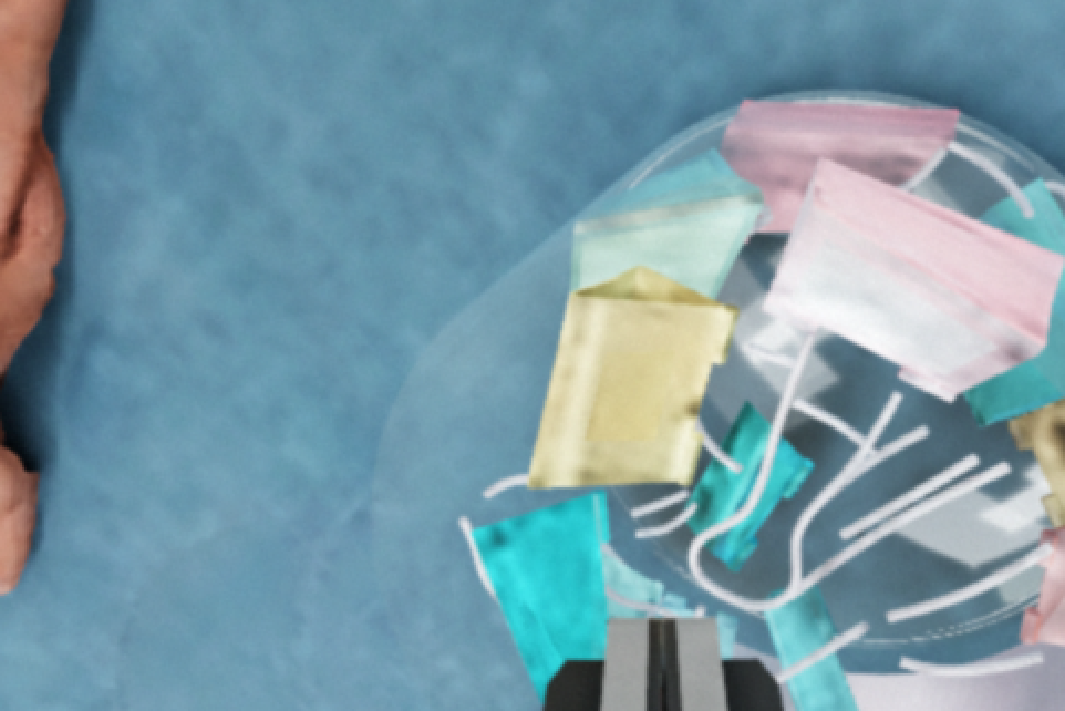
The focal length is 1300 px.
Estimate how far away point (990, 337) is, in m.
0.149
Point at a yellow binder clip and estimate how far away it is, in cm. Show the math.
Position in the image: (605, 433)
Edges: (612, 484), (661, 274)
Size in pixels = sqrt((661 - 612)^2 + (484 - 274)^2) = 216 px
Real size: about 3.0 cm
Distance = focal length * real size / size in pixels = 1300 * 3.0 / 216 = 18.1 cm
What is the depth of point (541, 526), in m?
0.198
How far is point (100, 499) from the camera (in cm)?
28.2
